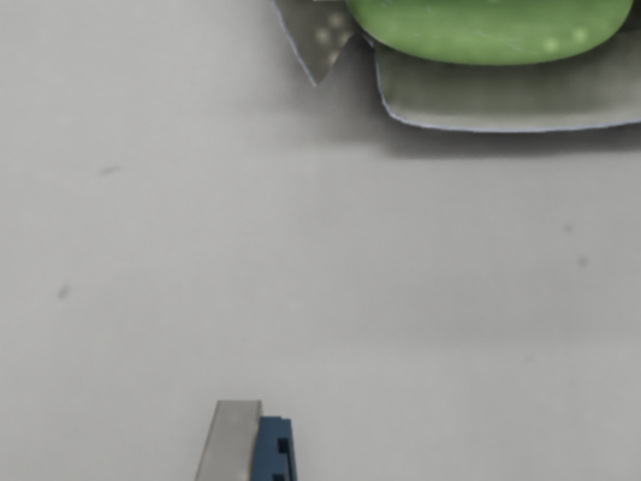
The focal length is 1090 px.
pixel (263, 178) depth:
0.175 m
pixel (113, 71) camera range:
0.190 m
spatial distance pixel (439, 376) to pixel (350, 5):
0.062 m
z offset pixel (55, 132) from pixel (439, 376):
0.029 m
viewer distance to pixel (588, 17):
0.167 m
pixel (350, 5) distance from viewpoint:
0.175 m
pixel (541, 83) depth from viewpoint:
0.176 m
